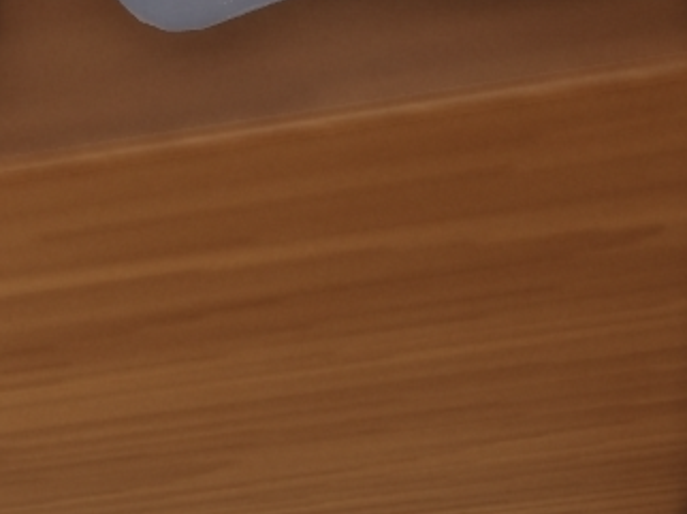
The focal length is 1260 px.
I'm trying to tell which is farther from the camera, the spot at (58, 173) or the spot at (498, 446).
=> spot at (498, 446)
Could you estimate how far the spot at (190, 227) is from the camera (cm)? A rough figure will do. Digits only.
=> 28
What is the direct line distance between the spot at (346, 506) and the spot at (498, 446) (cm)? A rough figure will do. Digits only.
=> 8
